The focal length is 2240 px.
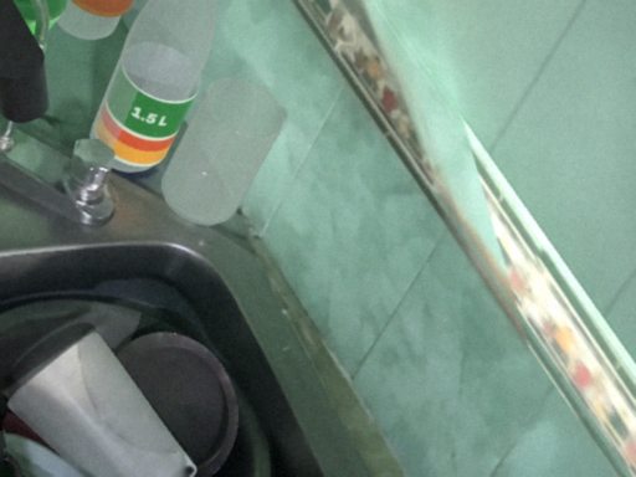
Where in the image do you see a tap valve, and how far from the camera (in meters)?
[93, 164], 2.277 meters

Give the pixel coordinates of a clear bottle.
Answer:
(138, 136)

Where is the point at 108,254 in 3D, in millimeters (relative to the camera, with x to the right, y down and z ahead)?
(-215, 16, 2306)

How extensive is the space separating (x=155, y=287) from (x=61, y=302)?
0.121 metres

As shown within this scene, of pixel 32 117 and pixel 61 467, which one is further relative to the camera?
pixel 61 467

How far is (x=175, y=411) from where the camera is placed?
2.328 meters

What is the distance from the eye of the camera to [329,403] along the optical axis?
2.273m

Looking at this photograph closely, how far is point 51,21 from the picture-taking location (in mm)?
2331

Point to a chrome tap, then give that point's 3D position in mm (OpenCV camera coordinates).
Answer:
(50, 180), at (-274, -59, 2301)

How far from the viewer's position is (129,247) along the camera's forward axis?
2316mm

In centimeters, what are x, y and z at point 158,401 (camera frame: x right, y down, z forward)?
(-16.6, 17.0, 233.7)

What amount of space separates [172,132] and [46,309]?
0.233 metres

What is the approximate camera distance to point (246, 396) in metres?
2.306

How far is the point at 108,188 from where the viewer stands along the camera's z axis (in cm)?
232.5

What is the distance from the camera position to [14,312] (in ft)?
7.421

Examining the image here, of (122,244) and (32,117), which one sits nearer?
(32,117)

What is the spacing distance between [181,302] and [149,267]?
5.9 centimetres

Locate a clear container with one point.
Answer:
(249, 124)

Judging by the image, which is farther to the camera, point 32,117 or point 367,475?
point 367,475

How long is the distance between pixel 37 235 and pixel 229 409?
10.35 inches

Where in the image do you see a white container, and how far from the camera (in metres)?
(129, 432), 2.215 metres

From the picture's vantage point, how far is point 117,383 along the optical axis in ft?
7.336
